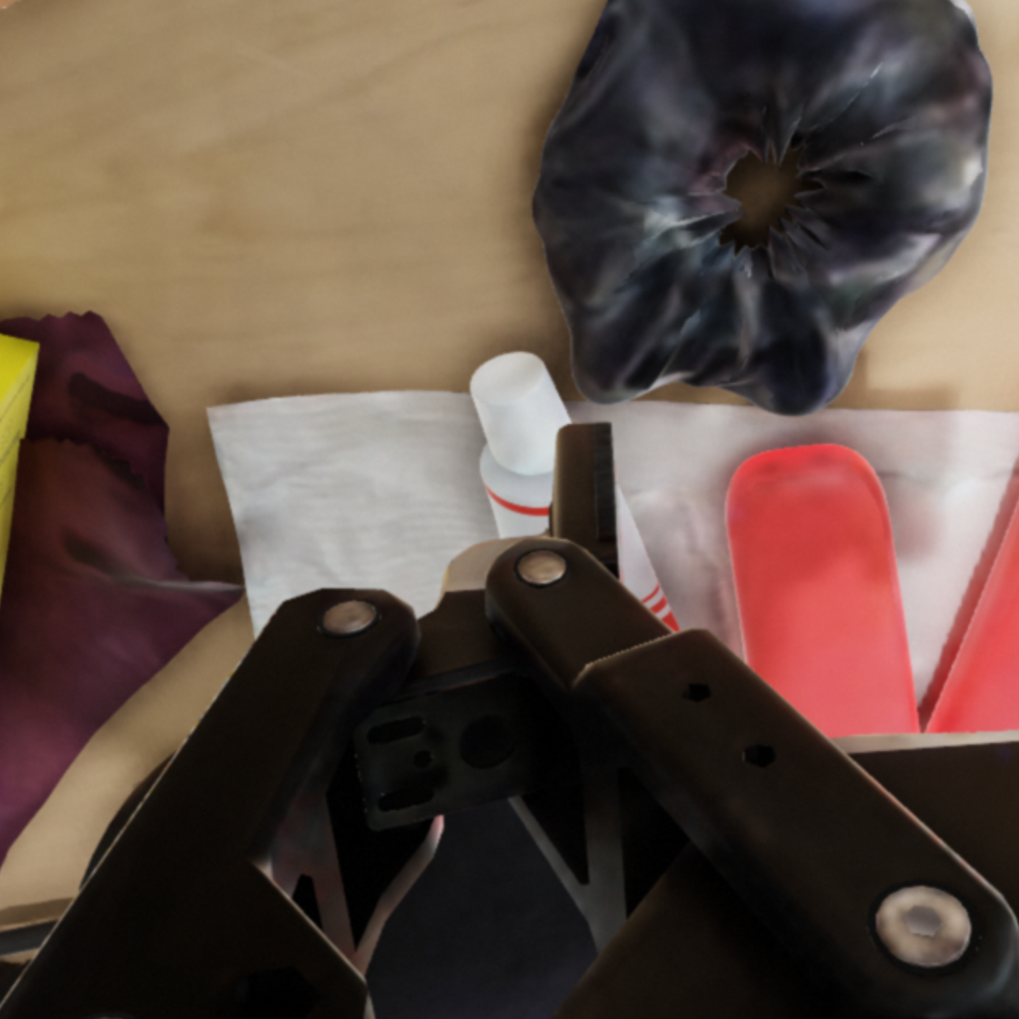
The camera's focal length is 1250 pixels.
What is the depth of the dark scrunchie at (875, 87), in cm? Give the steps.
Physical span ≈ 8.4 cm
Opposite edges: (540, 168), (984, 195)
Span in pixels = √((984 - 540)² + (195 - 168)²) = 445 px
Depth = focal length × physical span / span in pixels = 1250 × 8.4 / 445 = 23.6 cm
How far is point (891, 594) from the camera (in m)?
0.29
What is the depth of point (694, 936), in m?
0.08
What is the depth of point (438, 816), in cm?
12.2
